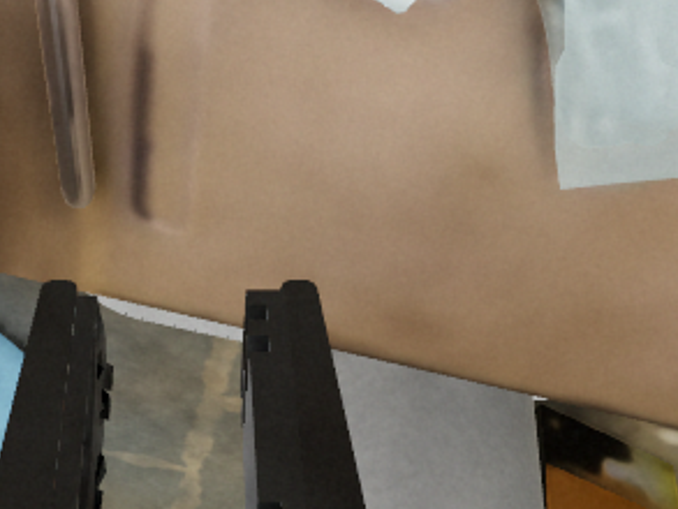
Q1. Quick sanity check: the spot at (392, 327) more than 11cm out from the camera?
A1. Yes.

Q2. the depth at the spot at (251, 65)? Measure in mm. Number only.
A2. 173

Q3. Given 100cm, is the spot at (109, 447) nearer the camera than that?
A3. No.

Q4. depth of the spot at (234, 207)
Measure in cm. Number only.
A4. 19.9

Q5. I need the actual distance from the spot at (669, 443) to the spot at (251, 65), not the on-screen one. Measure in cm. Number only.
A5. 152.9

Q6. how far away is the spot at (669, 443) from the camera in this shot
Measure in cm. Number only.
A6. 156.0

